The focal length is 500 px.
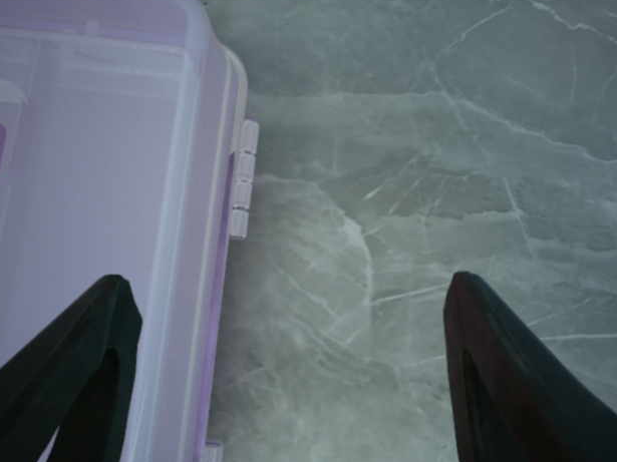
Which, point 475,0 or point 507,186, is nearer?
point 507,186

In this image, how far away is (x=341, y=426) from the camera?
0.28 m

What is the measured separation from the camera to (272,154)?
0.994 ft

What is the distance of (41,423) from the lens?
0.231 ft

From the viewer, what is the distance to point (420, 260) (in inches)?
11.60

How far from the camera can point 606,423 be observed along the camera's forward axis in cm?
6.4

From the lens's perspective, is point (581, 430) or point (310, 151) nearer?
point (581, 430)

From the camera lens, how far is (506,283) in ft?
0.97

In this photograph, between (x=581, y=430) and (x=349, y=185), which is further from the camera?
(x=349, y=185)

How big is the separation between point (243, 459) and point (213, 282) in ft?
0.37

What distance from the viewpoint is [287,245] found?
293mm

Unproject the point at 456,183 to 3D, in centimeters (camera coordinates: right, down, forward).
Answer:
(9.0, -2.9, 30.5)

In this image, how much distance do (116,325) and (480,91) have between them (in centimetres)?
28.4

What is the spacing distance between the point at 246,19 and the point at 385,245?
0.550ft

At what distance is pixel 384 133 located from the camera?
309 mm

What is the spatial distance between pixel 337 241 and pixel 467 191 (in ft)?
0.28

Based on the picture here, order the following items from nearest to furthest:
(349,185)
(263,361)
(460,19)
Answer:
(263,361) → (349,185) → (460,19)

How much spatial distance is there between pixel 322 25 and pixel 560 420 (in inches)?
11.92

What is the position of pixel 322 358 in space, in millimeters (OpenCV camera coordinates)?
(8, 71, 281)

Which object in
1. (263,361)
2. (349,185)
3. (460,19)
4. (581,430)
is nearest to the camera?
(581,430)

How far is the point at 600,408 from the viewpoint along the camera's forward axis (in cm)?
6.6

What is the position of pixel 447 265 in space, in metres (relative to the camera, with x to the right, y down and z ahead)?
(0.082, 0.020, 0.295)

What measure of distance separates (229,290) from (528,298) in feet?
0.57
